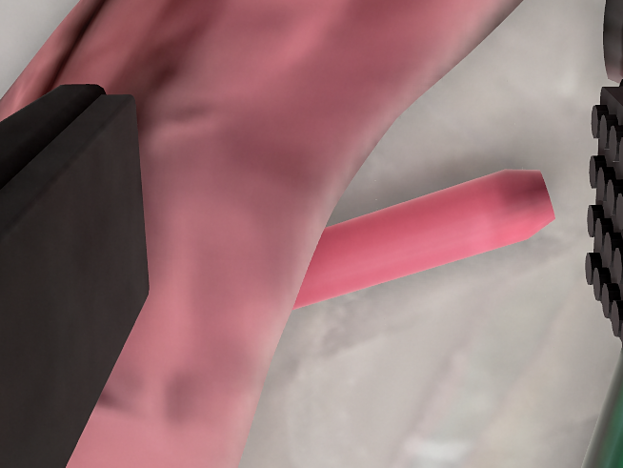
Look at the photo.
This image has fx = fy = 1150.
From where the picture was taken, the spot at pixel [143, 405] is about one hundred thirty-four millimetres away.
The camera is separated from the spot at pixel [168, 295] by one hundred twenty-eight millimetres.
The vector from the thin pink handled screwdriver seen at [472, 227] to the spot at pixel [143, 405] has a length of forty-seven millimetres.
